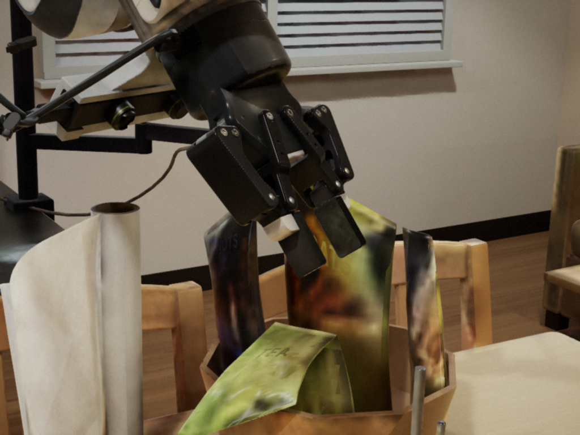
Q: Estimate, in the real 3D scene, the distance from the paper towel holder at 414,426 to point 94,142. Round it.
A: 1.07 meters
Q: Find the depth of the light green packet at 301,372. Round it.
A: Its depth is about 0.89 meters.
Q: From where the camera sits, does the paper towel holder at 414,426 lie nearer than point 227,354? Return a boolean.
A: true
